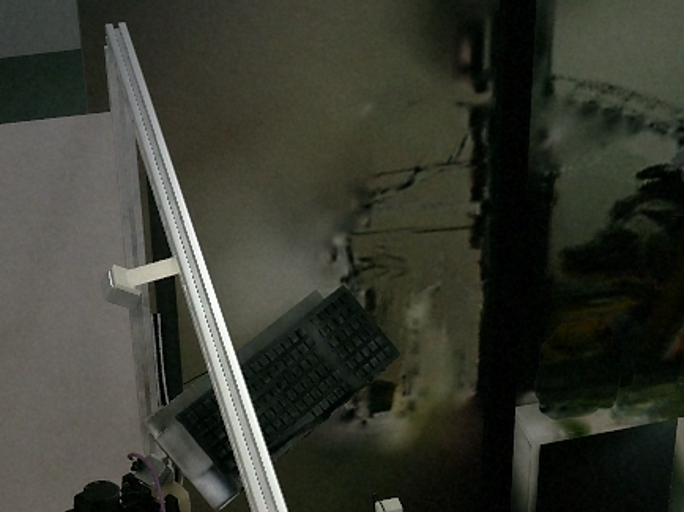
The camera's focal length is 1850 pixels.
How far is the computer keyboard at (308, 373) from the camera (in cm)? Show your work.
Real size ≈ 15.7 cm
Opposite edges: (277, 335), (337, 408)
Size in the image = sqrt((337 - 277)^2 + (408 - 335)^2) = 94 px
Distance from the camera = focal length * real size / size in the image = 1850 * 15.7 / 94 = 309.0 cm
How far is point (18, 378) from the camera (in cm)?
295.9
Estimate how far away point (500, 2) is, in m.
3.544
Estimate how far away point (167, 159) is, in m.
2.380
